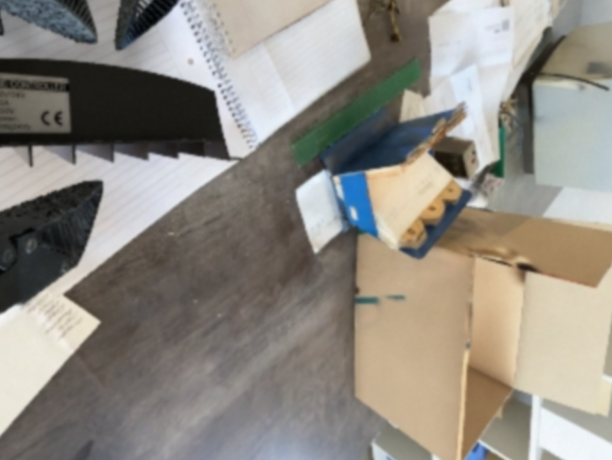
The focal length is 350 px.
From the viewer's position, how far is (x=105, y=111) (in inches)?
6.00

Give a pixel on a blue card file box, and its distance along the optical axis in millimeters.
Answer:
[382,132], 514 millimeters

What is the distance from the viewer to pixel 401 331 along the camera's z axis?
0.550 meters

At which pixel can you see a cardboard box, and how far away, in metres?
[442,364], 0.523 metres

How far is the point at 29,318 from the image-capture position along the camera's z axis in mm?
245

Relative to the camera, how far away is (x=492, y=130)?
2.514ft

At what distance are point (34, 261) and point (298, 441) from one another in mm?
538

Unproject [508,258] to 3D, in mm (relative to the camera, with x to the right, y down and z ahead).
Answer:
(210, 19, 449)

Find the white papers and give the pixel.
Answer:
[458, 38]

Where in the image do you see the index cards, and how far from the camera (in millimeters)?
(405, 199), 478 millimeters

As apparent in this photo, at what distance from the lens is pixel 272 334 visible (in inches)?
18.32

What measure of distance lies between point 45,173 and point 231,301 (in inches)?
9.31

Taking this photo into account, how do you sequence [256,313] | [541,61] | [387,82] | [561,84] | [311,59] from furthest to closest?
[541,61] → [561,84] → [387,82] → [256,313] → [311,59]

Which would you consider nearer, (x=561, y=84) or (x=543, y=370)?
(x=543, y=370)

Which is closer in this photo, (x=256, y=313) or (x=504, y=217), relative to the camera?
(x=256, y=313)

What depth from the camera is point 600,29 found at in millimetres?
1008

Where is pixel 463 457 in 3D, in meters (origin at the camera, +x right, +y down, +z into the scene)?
(0.189, 0.286, 0.579)

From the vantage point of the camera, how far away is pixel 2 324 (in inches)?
9.14

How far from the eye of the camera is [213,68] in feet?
0.960

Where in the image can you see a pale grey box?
[552, 112]

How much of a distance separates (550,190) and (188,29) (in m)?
1.404

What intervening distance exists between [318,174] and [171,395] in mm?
295
